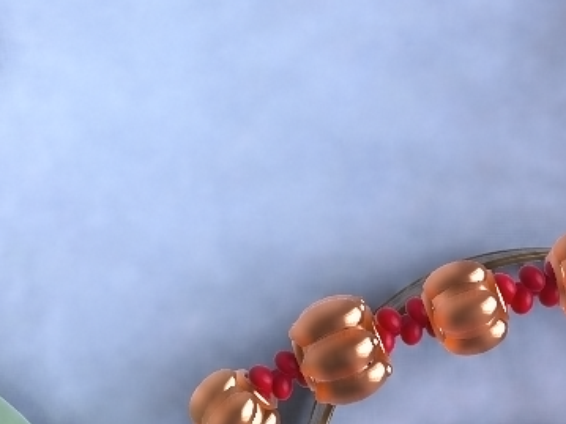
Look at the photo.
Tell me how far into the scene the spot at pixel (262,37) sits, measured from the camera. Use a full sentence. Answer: The camera is separated from the spot at pixel (262,37) by 0.123 m.
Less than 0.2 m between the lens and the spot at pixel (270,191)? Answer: Yes
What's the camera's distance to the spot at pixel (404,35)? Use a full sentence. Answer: The range from the camera to the spot at pixel (404,35) is 0.122 m.
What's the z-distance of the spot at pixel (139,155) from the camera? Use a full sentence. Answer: The distance from the camera to the spot at pixel (139,155) is 0.122 m.
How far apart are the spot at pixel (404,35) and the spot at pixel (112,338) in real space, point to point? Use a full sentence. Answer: The spot at pixel (404,35) and the spot at pixel (112,338) are 0.058 m apart.
